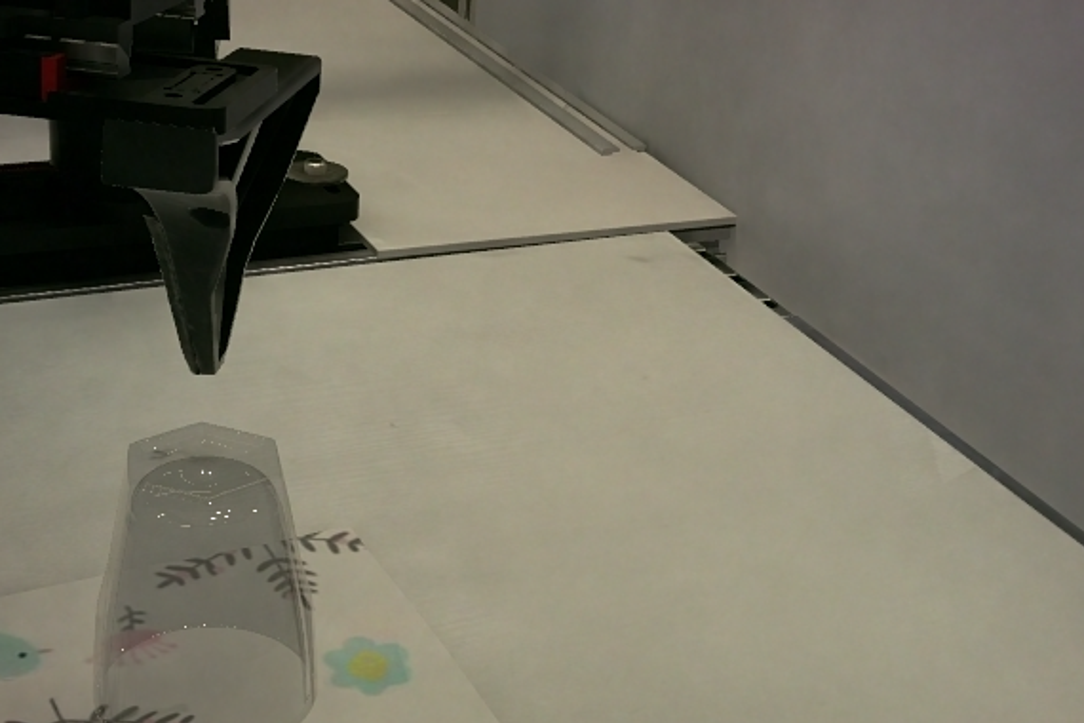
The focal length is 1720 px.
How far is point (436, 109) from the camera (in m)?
0.968
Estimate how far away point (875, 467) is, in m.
0.647
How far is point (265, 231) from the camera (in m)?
0.772
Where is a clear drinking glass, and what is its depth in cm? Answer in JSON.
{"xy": [217, 661], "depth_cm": 45.2}
